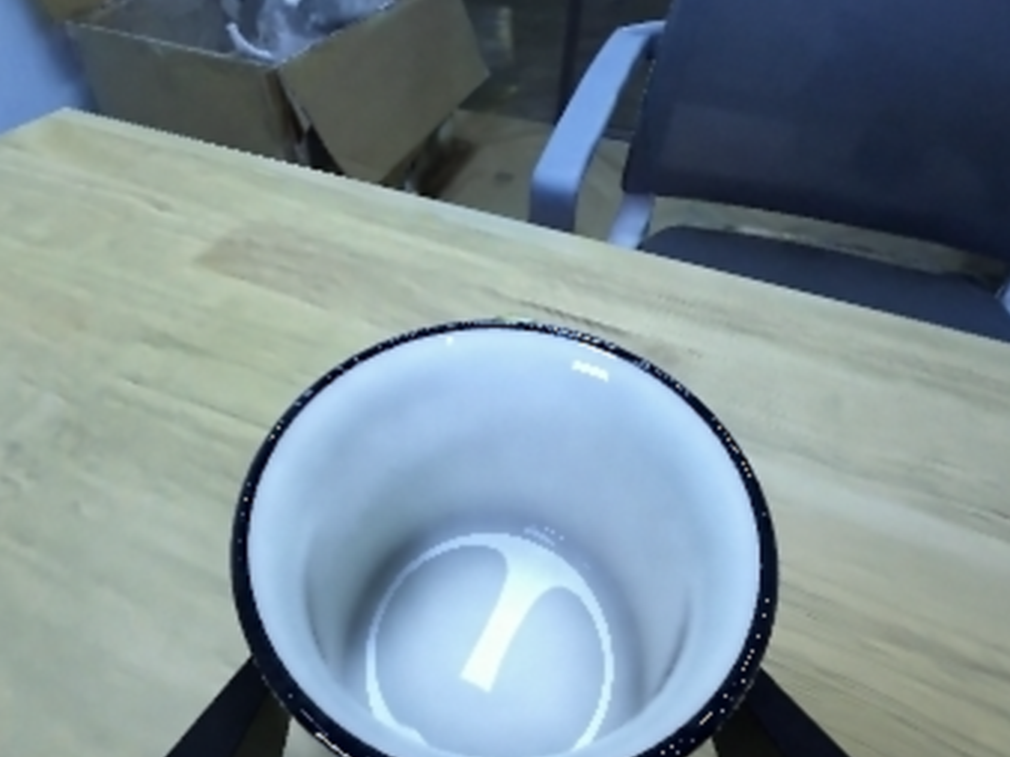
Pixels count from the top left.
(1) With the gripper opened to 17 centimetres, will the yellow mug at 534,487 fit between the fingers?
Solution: yep
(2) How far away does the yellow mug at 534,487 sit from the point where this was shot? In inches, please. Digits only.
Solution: 6.9
